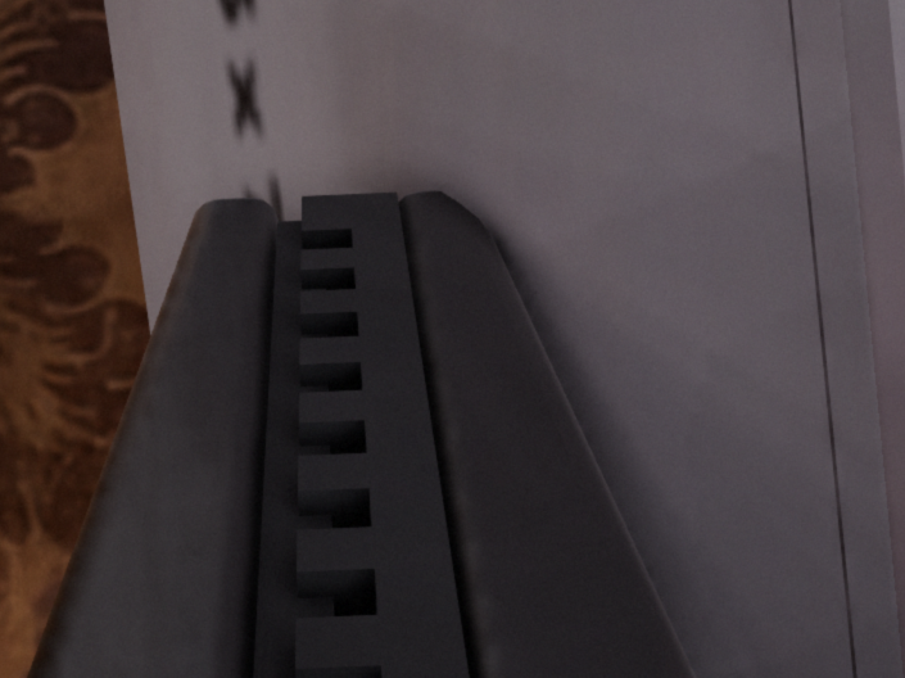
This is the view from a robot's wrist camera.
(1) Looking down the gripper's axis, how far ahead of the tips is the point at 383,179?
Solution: 0.5 centimetres.
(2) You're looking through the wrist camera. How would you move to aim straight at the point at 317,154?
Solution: 0.1 centimetres to the left, 1.0 centimetres up.
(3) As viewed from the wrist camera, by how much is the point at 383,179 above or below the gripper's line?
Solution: 1.1 centimetres up.
